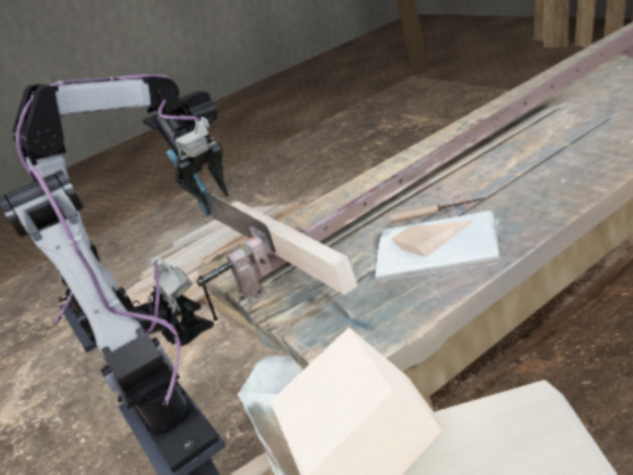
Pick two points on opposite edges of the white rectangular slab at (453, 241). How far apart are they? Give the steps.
True span ≈ 23.4 cm
Edge pixels: (377, 256), (495, 234)
Span in pixels = sqrt((495 - 377)^2 + (256 - 234)^2) = 120 px
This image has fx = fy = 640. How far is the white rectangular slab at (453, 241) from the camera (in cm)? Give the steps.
Depth = focal length * true span / span in pixels = 640 * 23.4 / 120 = 124.8 cm
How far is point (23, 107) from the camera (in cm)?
117.8
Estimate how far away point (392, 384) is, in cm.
45.3
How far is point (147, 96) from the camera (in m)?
1.277
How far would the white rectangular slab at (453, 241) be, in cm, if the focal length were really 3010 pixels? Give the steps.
Depth = focal length * true span / span in pixels = 3010 * 23.4 / 120 = 587.0 cm
